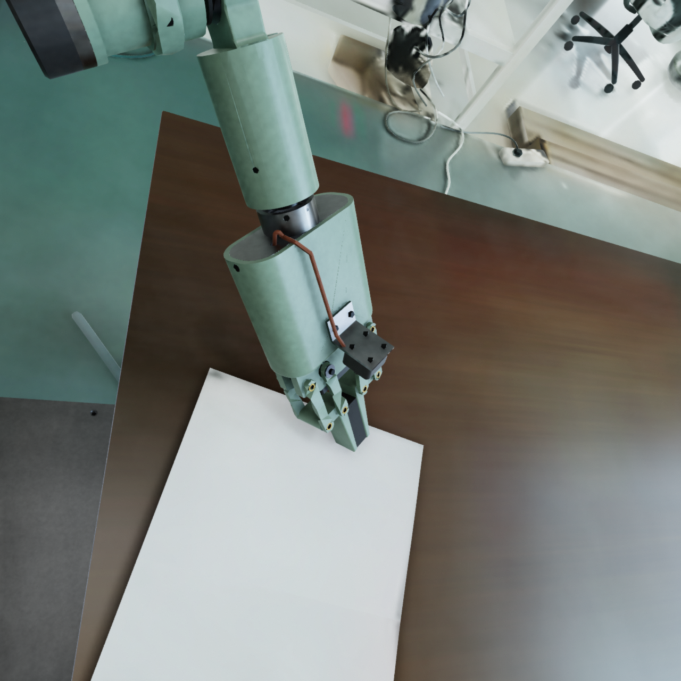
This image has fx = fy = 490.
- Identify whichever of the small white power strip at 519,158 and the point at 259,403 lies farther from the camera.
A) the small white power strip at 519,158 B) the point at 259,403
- A) the small white power strip at 519,158
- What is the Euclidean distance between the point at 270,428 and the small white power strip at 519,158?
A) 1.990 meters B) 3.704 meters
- A) 1.990 meters
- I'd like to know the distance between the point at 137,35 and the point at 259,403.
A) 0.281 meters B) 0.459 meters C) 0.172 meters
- A) 0.281 meters
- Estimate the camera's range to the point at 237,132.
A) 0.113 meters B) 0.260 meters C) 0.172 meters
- B) 0.260 meters
